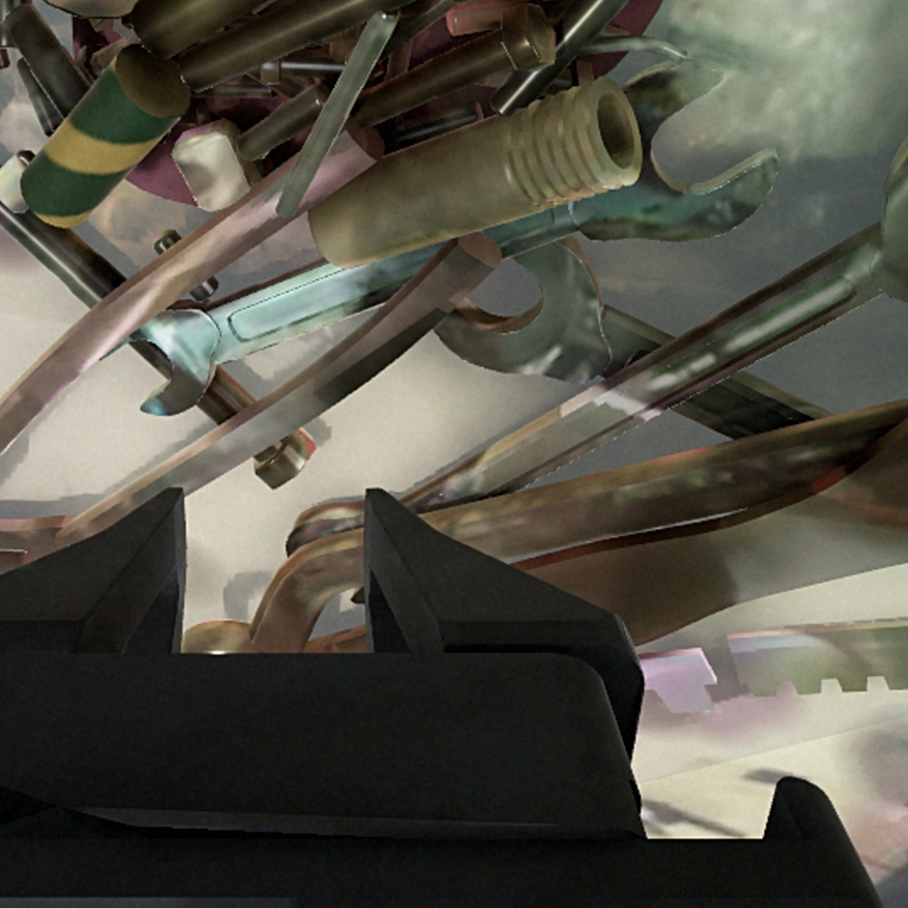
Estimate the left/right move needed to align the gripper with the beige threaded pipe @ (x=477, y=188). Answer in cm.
About 3.2 cm to the right, I think.

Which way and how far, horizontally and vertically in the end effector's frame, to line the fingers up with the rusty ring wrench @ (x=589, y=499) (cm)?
The alignment correction needed for the rusty ring wrench @ (x=589, y=499) in the gripper's own frame is 6.3 cm to the right and 2.3 cm down.

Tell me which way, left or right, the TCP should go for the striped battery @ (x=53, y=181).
It's left for the striped battery @ (x=53, y=181).

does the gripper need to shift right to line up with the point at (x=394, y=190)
Yes.

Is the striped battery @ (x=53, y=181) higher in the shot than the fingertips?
Yes.

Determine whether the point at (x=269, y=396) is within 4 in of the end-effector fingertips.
Yes.

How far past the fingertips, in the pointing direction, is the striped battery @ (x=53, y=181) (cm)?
Close to 4.1 cm.

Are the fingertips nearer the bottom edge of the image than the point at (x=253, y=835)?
No.

